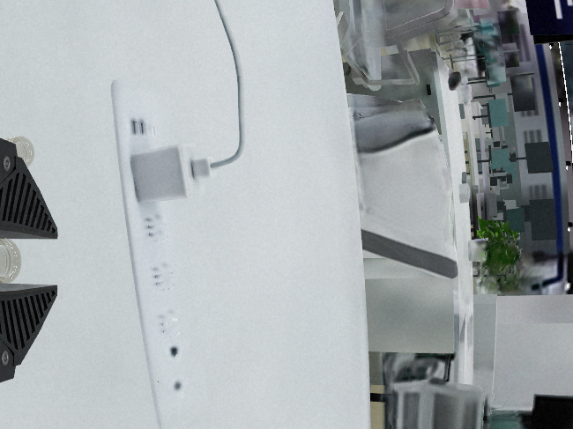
1. How far off is the white charger cable at (x=200, y=172) from whoever took this picture in mm? Tell me briefly.
Close to 378 millimetres.
2. Find the distance between the white power adapter at (x=152, y=181) and the camera. Report lengths in mm. Tell me briefly.
Close to 388 millimetres.
3. Could you tell me how far apart the spot at (x=95, y=144) and the white power adapter at (x=152, y=181) really are in mm? Tell me briefly.
I'd say 53 millimetres.
4. Not the pixel distance, the real one: how far is the spot at (x=245, y=216) from the white charger cable at (x=200, y=172) in mm? Tell me briefly.
That's roughly 189 millimetres.
5. Distance of the spot at (x=74, y=68) relative to the spot at (x=1, y=125) in mm? Tell me briefly.
I'd say 82 millimetres.
6. Which of the spot at (x=41, y=211) or the spot at (x=268, y=408) is the shorter distance from the camera? Tell me briefly.
the spot at (x=41, y=211)
